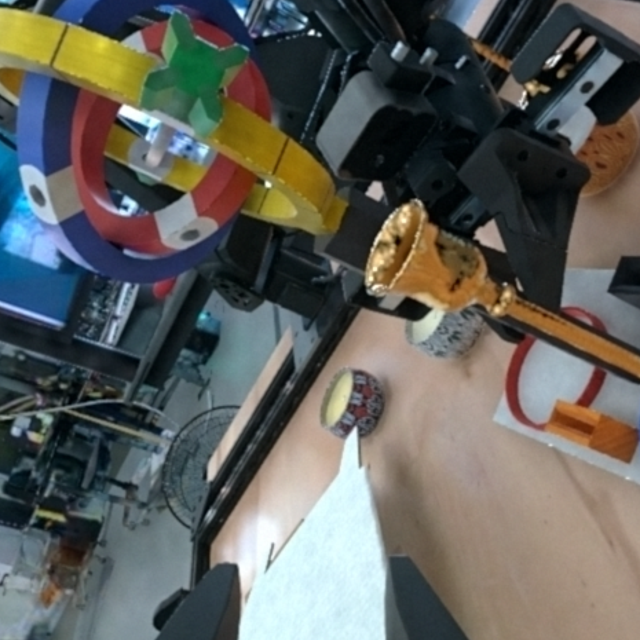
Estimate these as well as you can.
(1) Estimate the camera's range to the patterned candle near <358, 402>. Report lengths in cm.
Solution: 54.6 centimetres
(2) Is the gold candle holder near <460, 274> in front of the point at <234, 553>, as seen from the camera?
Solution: yep
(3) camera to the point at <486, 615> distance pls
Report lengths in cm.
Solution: 36.2 centimetres
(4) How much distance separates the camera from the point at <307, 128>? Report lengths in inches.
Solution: 16.0 inches
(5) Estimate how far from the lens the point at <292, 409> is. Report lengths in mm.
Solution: 750 millimetres
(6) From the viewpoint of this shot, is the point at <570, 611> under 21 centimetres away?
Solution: nope
